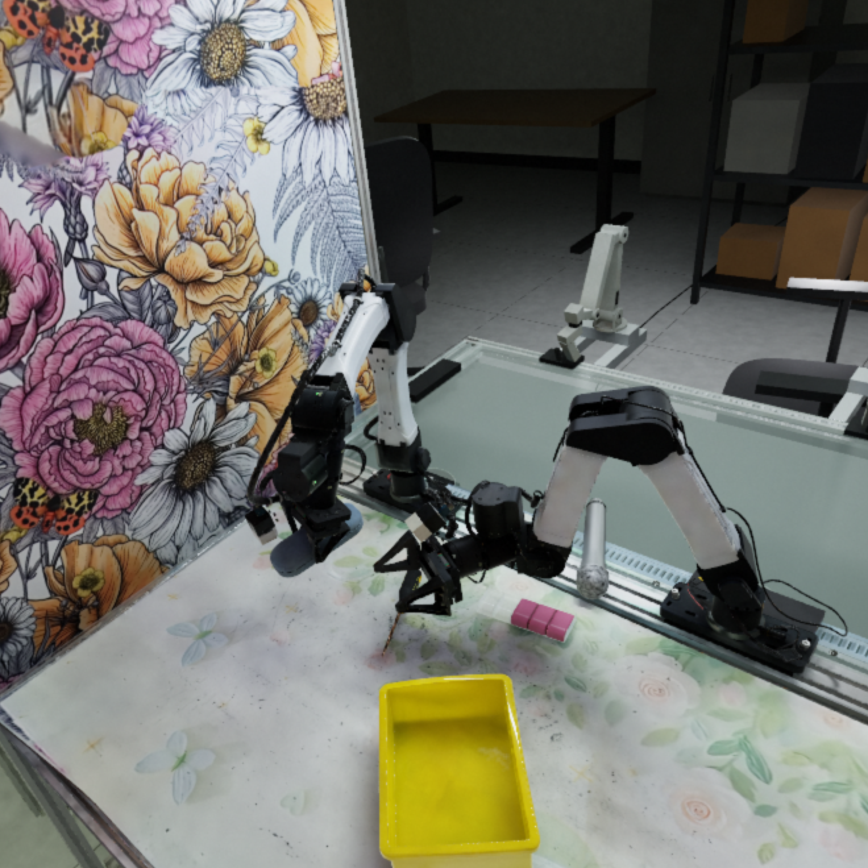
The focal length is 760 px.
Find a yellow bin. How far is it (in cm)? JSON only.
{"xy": [464, 808], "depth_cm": 96.3}
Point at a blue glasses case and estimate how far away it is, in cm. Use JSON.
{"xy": [282, 560], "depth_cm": 117.8}
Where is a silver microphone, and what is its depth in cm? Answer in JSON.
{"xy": [594, 584], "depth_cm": 118.8}
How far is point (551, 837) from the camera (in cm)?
91.9
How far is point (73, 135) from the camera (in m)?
1.124
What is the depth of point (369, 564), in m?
1.362
